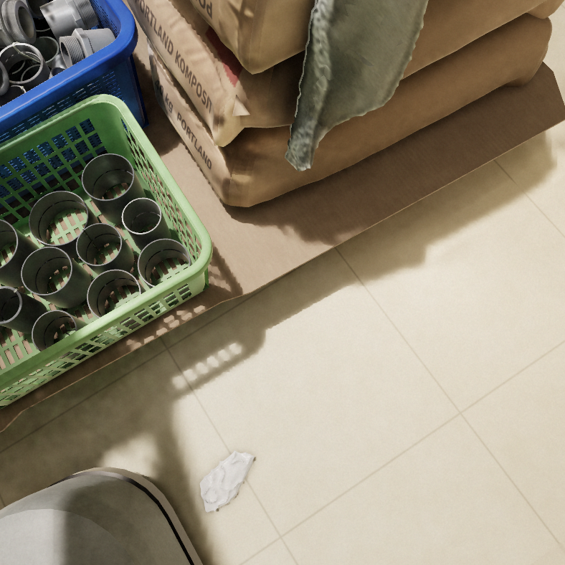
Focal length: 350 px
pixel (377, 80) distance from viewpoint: 45 cm
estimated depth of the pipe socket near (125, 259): 56 cm
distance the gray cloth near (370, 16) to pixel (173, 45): 26 cm
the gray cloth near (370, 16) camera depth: 38 cm
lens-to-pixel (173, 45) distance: 50 cm
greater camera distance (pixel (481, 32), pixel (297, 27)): pixel (481, 32)
